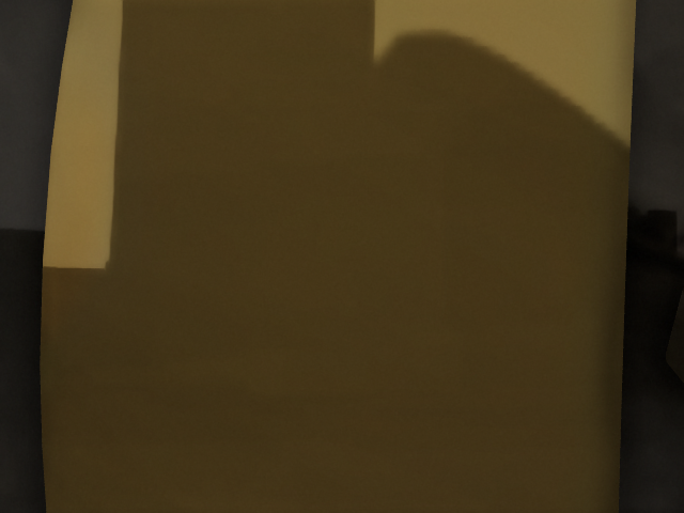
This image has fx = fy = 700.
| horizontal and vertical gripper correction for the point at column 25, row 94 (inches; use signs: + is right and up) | [-1.7, 0.8] |
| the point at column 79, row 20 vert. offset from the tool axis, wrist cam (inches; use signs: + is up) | 1.2 |
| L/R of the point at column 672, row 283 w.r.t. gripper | right |
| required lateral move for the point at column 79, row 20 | left |
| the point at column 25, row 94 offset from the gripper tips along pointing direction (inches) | 0.9 |
